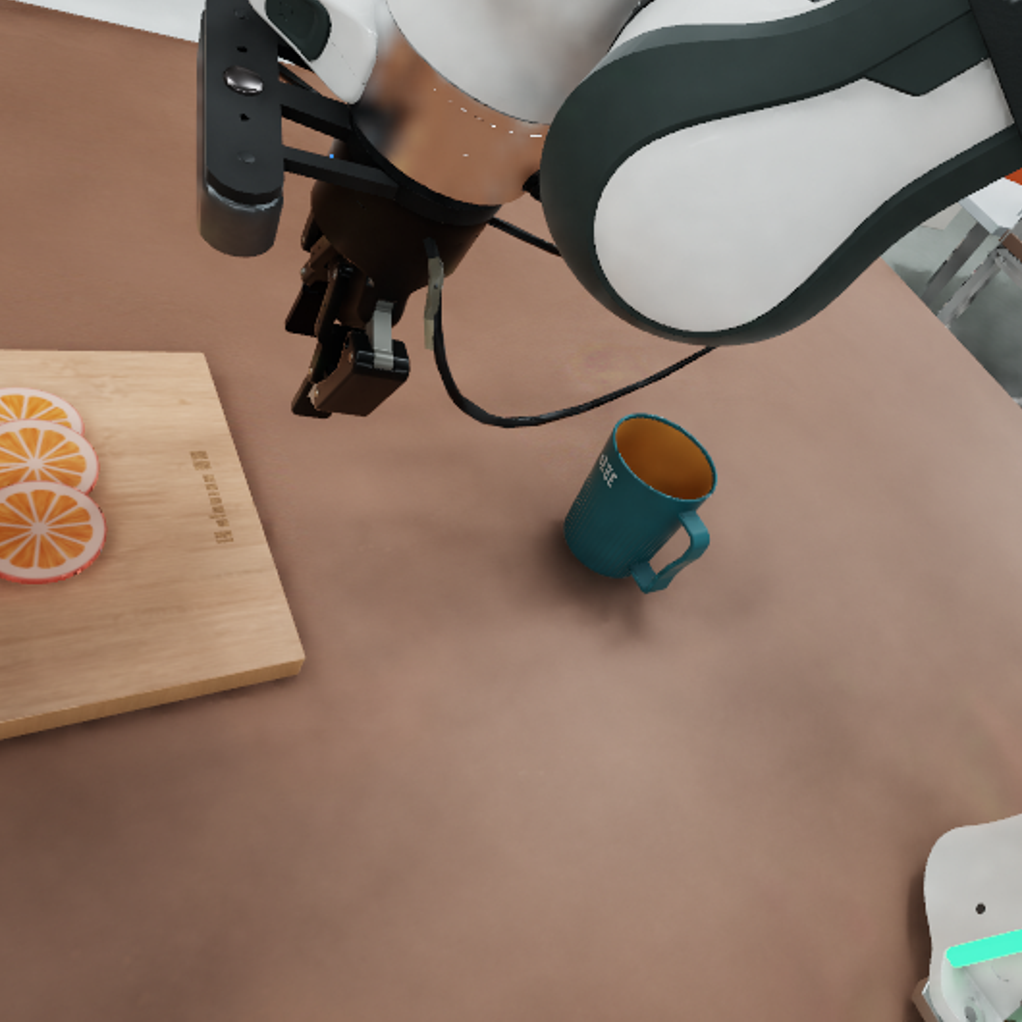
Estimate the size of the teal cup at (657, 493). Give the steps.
Actual size ≈ 11.8 cm
Edge pixels: (611, 578), (690, 433)
Size in the image = √((690 − 611)² + (578 − 433)²) = 165 px
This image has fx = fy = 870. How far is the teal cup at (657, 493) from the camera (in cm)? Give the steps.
Depth = focal length × actual size ÷ size in the image = 870 × 11.8 ÷ 165 = 62.2 cm
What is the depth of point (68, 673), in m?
0.402
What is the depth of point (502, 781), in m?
0.484
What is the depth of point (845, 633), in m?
0.709
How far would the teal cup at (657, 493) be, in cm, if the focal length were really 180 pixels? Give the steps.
Depth = focal length × actual size ÷ size in the image = 180 × 11.8 ÷ 165 = 12.9 cm
